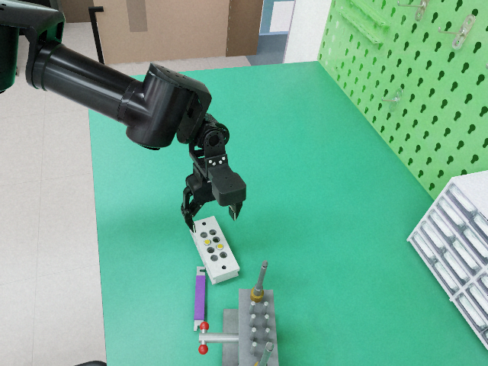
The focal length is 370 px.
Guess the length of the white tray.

around 15.1 centimeters

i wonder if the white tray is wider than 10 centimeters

no

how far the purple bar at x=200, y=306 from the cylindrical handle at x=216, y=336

around 13.8 centimeters

